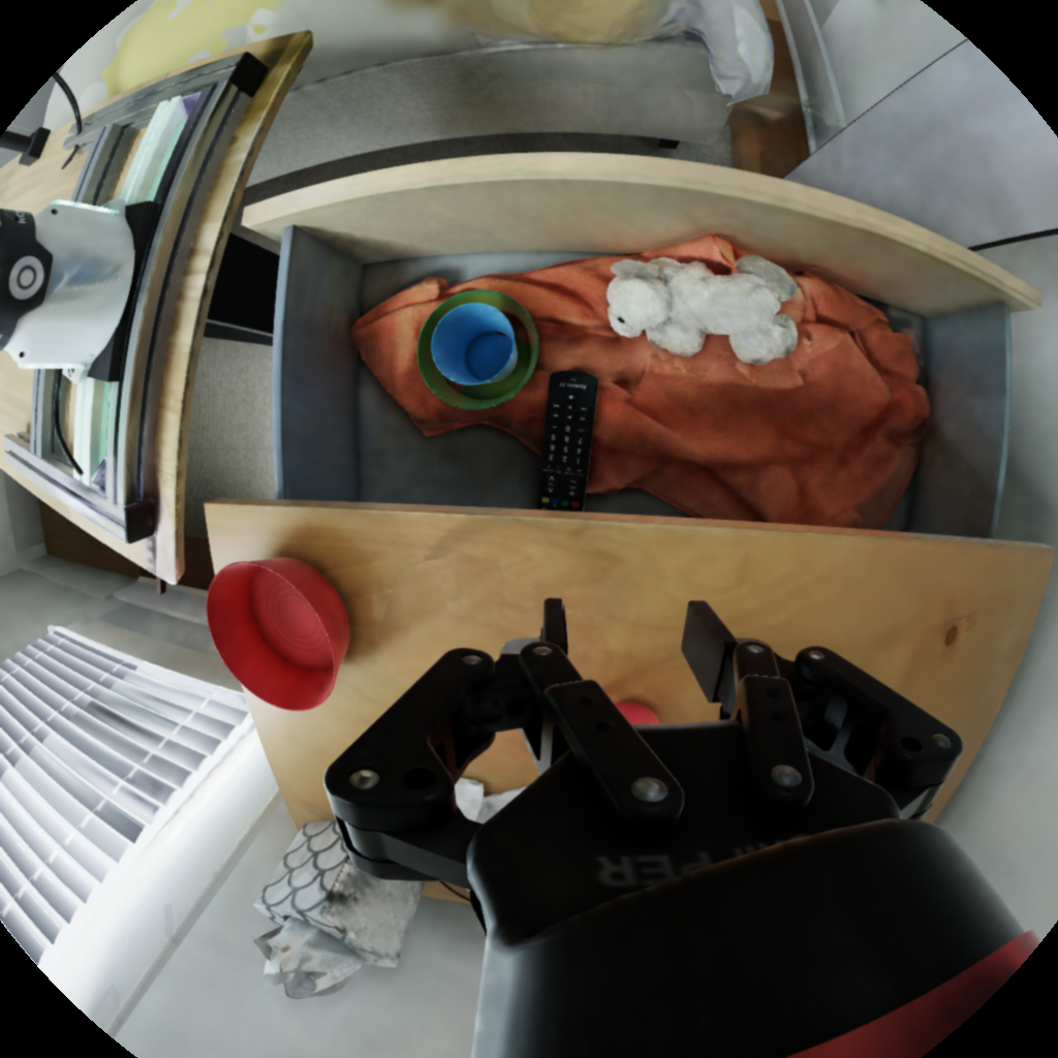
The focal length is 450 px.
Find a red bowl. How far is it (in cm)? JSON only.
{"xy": [272, 629], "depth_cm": 33.0}
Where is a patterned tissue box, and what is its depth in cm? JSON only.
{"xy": [314, 943], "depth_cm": 25.4}
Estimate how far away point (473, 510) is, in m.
0.294
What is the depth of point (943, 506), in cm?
38.2
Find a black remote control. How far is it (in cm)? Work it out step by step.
Pixel: (572, 466)
Endpoints: (543, 438), (590, 443)
Span in the image = sqrt((590 - 543)**2 + (443 - 438)**2) = 47 px
Physical span ~ 4.9 cm
Depth = focal length * physical span / span in the image = 450 * 4.9 / 47 = 46.9 cm
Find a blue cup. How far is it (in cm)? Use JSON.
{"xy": [472, 339], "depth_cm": 44.8}
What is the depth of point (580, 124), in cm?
66.7
